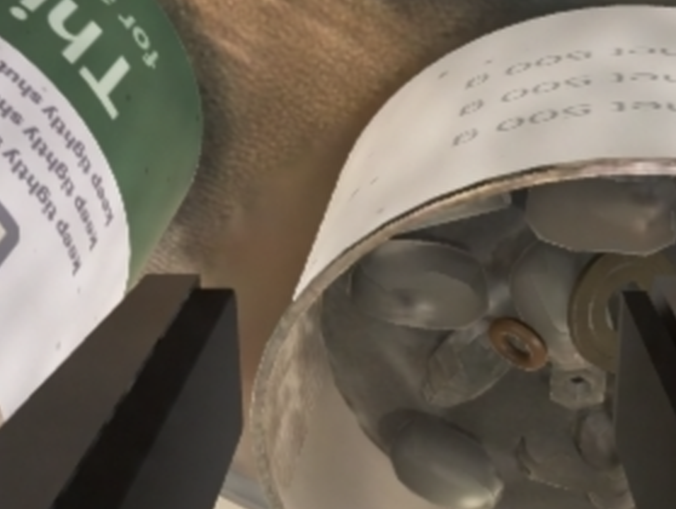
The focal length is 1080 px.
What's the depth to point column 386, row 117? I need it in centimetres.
24.3 cm
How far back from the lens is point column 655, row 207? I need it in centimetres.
20.4 cm
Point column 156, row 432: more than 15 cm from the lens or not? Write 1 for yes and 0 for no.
0
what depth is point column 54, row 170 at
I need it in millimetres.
202 mm
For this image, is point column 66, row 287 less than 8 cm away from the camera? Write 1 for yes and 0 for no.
0
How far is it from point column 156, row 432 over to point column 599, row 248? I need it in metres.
0.161 m
